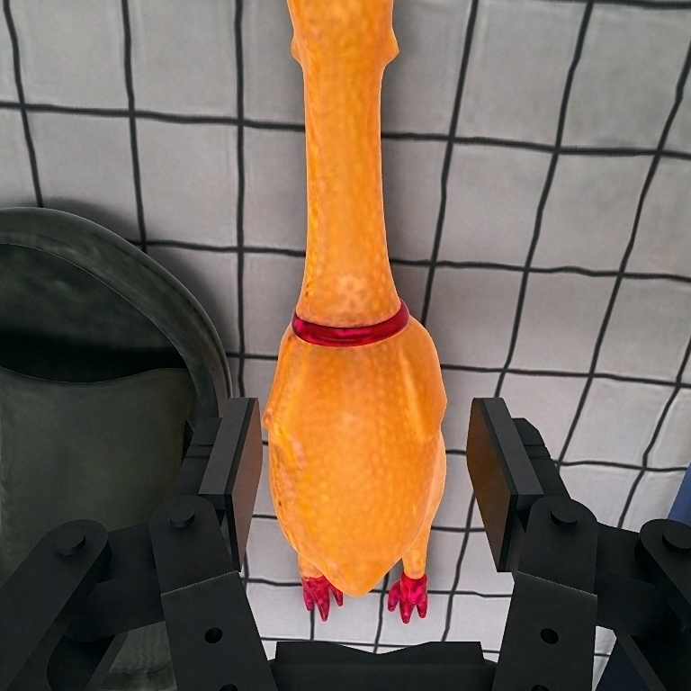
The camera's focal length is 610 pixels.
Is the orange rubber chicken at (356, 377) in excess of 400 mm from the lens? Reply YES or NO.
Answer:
NO
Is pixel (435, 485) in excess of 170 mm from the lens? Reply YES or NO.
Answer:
YES
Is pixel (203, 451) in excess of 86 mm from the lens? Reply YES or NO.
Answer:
YES
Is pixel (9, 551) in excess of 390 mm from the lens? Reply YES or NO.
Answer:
NO
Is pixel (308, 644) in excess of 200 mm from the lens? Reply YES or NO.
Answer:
NO
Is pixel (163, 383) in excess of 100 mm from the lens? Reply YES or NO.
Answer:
YES
